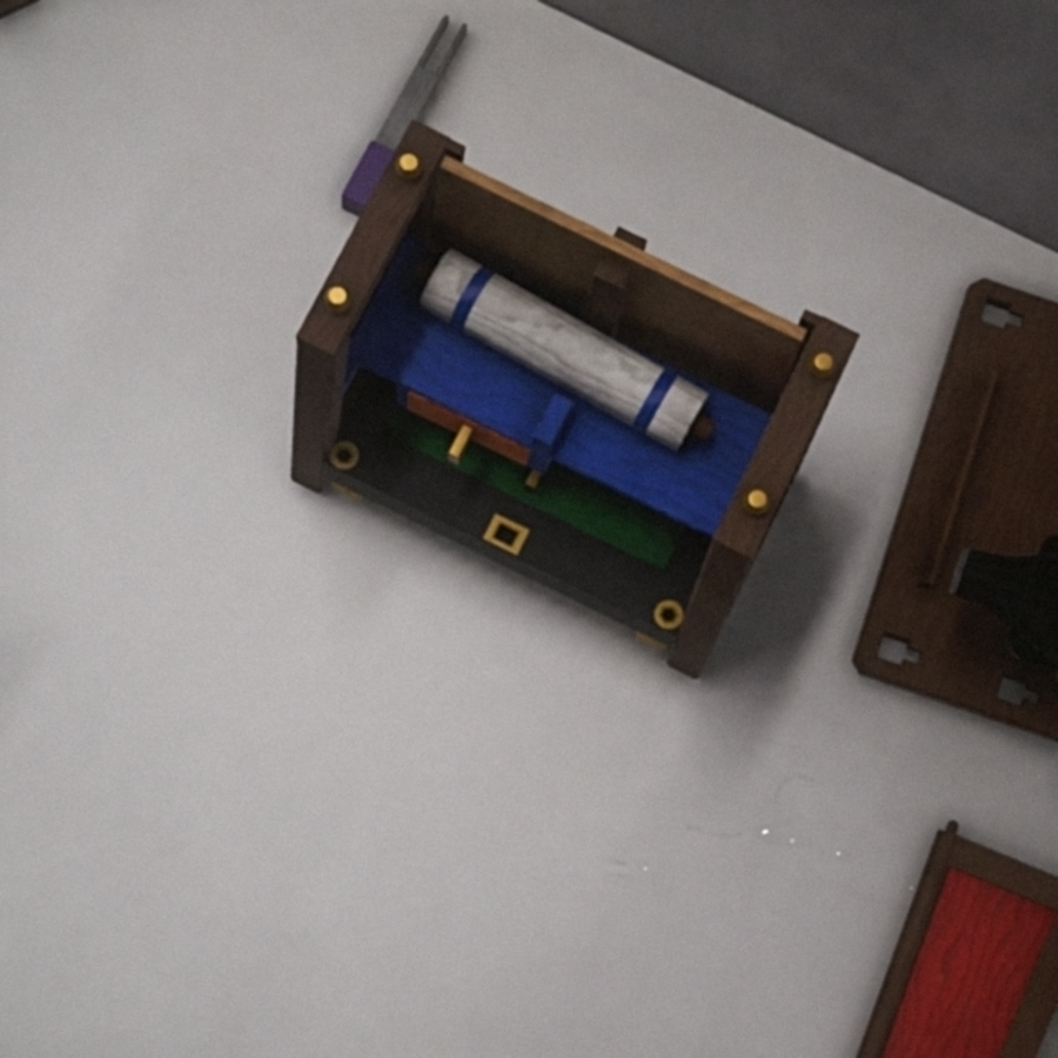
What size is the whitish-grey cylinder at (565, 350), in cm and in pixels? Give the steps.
True size ~ 13.2 cm
Edges: (416, 266), (710, 432)
Size in pixels = sqrt((710 - 416)**2 + (432 - 266)**2) = 338 px
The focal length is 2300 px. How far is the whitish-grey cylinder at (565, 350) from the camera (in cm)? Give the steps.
Depth = focal length * true size / size in pixels = 2300 * 13.2 / 338 = 89.8 cm
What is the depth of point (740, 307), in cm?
82.9
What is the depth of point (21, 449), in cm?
103.1
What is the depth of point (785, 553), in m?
1.038
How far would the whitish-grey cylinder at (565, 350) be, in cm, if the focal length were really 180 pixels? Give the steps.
Depth = focal length * true size / size in pixels = 180 * 13.2 / 338 = 7.0 cm
